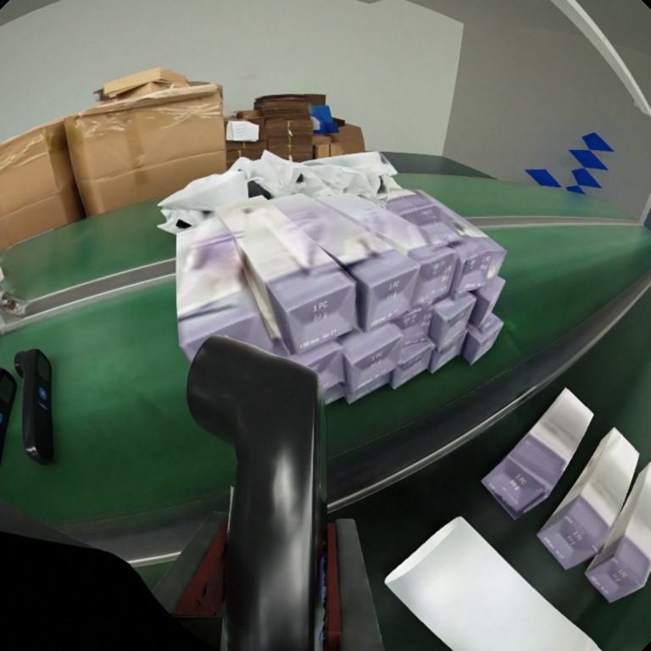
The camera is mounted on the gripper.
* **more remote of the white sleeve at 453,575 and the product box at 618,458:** The product box.
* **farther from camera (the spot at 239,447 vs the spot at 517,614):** The spot at 517,614.
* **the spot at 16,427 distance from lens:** 21.0 centimeters.
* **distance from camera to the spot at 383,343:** 22.0 centimeters.
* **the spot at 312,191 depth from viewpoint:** 48.1 centimeters.
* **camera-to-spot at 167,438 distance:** 24.1 centimeters.
